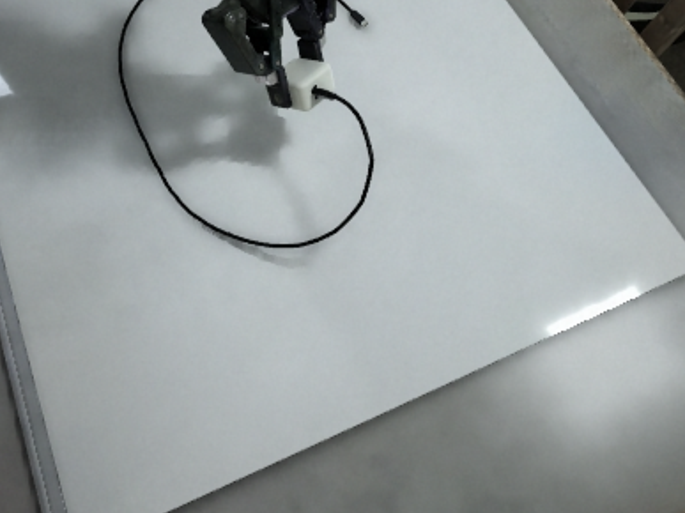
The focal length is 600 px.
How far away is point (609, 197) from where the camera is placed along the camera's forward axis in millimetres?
589

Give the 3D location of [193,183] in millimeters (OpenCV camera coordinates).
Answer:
(-144, -71, 578)

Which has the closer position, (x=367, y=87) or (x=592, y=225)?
(x=592, y=225)

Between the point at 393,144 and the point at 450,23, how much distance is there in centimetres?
16.9

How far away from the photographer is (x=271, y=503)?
1.566ft

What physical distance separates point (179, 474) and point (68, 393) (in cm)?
11.7

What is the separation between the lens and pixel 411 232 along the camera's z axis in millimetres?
568

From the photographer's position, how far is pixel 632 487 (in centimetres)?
49.4

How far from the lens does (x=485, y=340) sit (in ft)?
1.74

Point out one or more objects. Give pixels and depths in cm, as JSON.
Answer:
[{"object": "white charger", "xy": [296, 71], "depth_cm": 52.9}]

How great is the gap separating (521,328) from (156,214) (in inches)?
13.69

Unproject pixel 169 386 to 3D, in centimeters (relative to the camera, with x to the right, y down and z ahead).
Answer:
(-14.6, 10.9, 50.1)

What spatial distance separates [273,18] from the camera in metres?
0.47

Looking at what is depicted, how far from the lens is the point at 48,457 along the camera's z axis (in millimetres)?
471

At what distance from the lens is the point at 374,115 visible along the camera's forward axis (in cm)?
61.7

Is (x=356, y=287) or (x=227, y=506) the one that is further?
(x=356, y=287)

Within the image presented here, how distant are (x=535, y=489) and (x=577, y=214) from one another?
0.828 feet

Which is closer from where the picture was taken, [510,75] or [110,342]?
[110,342]
